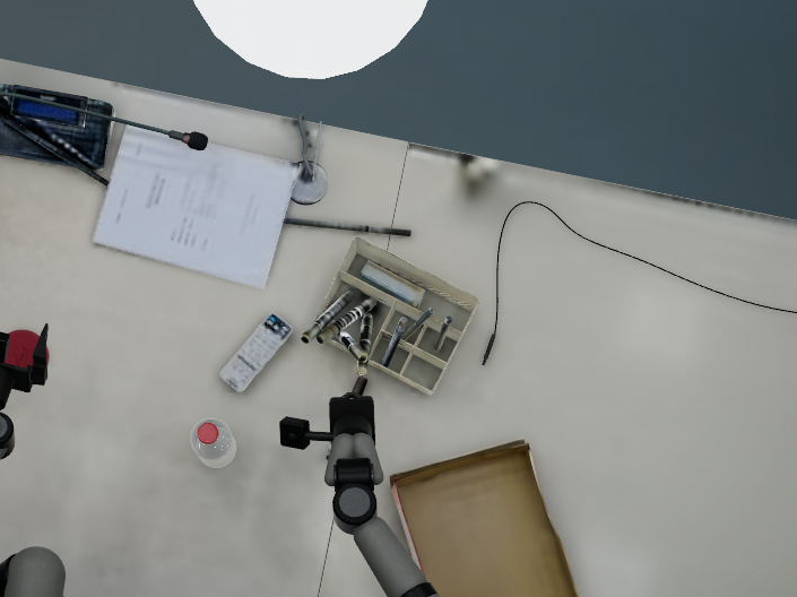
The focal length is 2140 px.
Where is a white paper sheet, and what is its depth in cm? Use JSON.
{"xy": [188, 206], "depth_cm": 352.2}
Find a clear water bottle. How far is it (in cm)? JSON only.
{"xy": [226, 450], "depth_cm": 330.2}
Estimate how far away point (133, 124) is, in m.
3.467
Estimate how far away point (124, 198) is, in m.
3.522
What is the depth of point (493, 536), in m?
3.415
